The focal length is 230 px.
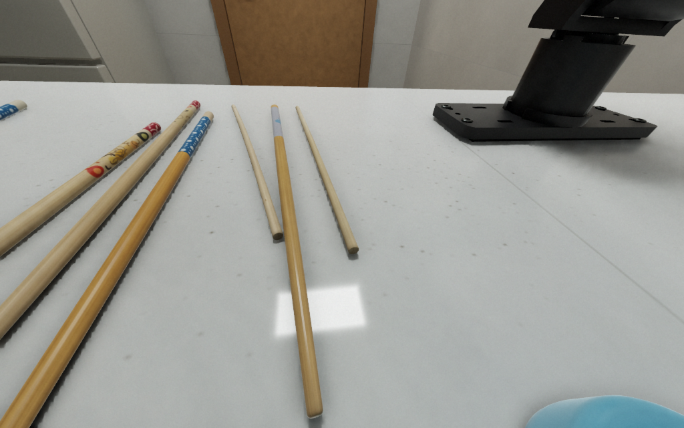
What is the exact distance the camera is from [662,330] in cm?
8.0

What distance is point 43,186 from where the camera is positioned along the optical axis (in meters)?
0.12

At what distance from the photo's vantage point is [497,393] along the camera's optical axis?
2.52 inches

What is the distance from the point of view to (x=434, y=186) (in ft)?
0.47

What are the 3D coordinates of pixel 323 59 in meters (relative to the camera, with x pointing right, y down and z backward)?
(-0.125, -1.051, -1.553)

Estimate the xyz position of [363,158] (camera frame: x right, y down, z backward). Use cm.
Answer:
(1.5, -4.0, -16.6)

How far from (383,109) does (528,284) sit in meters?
0.22

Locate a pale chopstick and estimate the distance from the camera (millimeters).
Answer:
(14,307), 70 millimeters

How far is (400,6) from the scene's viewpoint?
4.748ft

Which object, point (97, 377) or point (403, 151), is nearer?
point (97, 377)

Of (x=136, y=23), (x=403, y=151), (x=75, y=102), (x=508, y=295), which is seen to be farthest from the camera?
(x=136, y=23)

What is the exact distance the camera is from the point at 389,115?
242 mm

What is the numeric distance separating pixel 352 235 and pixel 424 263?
0.03 m

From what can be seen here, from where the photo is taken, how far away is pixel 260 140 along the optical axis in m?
0.18

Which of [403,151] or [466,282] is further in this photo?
[403,151]

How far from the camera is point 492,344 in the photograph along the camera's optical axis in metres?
0.07

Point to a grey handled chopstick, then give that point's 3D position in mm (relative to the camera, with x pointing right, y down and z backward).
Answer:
(284,186), at (-31, -15, -123)

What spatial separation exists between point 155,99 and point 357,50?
65.31 inches

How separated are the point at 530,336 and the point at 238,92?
1.112ft

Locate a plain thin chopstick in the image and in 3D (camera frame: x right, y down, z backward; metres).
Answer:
(274, 226), at (-0.030, 0.006, -0.103)

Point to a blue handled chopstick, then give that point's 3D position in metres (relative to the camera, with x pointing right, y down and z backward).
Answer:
[61, 347], at (-0.077, 0.037, -0.063)
